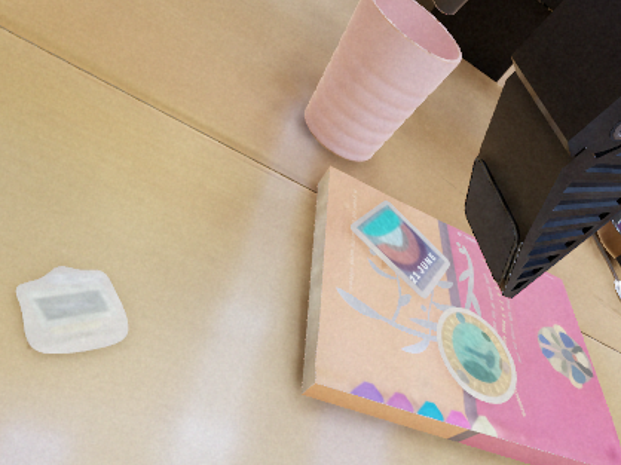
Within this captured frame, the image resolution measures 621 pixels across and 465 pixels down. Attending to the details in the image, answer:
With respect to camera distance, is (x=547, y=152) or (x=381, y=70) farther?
(x=381, y=70)

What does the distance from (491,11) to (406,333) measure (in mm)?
587

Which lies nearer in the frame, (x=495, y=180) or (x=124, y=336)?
(x=495, y=180)

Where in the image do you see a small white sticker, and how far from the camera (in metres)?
(64, 294), 0.222 metres

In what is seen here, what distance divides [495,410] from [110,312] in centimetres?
20.5

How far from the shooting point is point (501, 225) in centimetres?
10.8

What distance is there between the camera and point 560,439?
0.942 feet

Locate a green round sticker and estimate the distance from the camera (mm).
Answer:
(495, 378), 290 mm

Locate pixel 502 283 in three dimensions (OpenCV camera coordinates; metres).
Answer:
(0.046, 0.012, 0.116)

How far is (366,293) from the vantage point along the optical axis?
285 millimetres

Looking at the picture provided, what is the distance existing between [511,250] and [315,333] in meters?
0.16

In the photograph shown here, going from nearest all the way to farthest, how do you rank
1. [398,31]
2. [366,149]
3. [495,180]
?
[495,180] < [398,31] < [366,149]

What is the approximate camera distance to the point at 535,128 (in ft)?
0.30

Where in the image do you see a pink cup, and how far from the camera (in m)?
[394,70], 0.330 m

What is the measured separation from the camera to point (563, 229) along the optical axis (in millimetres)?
100

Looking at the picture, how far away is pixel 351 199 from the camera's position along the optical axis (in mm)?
336

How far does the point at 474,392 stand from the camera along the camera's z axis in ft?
0.90

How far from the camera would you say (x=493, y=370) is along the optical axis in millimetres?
294

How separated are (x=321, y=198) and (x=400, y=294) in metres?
0.08

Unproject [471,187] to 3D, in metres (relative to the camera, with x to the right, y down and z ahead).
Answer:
(0.040, -0.011, 0.122)
